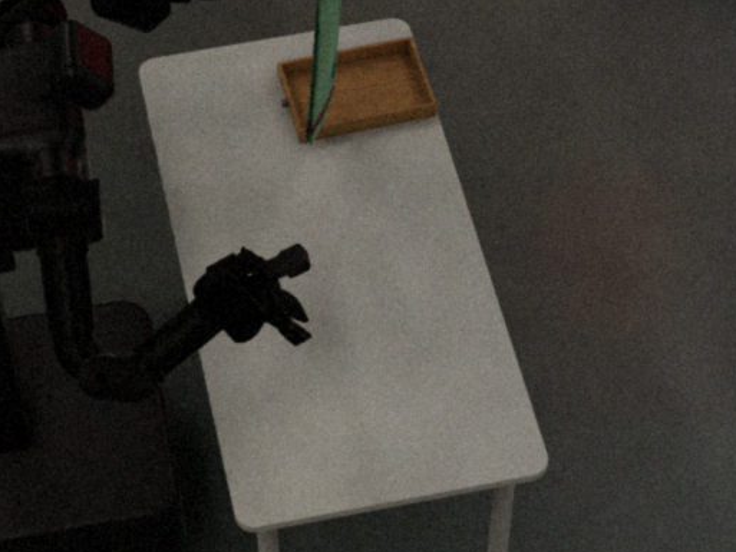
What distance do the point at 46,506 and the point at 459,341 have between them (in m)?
0.98

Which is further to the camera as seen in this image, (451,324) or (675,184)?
(675,184)

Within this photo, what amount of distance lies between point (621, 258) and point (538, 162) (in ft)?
1.18

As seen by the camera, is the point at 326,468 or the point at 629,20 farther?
the point at 629,20

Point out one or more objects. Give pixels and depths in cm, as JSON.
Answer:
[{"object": "hand towel", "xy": [323, 72], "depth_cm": 436.3}]

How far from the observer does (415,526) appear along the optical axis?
4961mm

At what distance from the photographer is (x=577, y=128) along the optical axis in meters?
5.68

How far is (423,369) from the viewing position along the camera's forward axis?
13.968 feet

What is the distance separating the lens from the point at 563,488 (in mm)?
5028

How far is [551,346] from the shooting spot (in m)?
5.27

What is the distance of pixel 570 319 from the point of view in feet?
17.44

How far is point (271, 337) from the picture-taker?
14.111 ft

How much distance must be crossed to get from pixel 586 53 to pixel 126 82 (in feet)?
3.98

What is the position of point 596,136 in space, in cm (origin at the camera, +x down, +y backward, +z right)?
(-35.7, -566.2, 58.4)

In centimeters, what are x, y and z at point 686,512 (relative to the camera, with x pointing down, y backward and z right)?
(53.6, -499.4, 72.0)

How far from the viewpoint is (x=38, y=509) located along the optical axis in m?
4.60

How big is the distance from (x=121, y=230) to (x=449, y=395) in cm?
150.0
